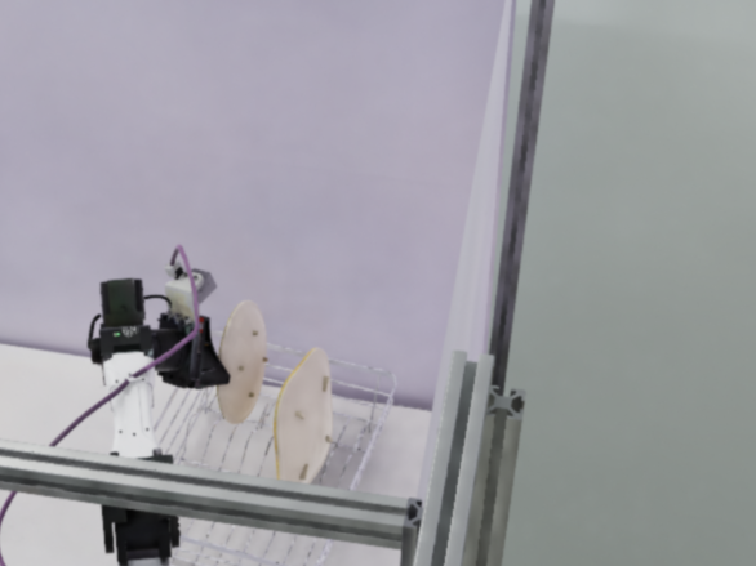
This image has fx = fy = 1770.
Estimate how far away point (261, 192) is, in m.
2.55
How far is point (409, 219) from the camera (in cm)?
251.9
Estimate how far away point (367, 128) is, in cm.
242.2
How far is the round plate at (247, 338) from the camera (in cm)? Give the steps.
Physical span ≈ 17.8 cm
Opposite edges: (240, 422), (245, 300)
Span in pixels = √((245 - 240)² + (422 - 300)²) = 122 px
Distance from the camera = focal length × physical span / span in pixels = 1770 × 17.8 / 122 = 258.2 cm
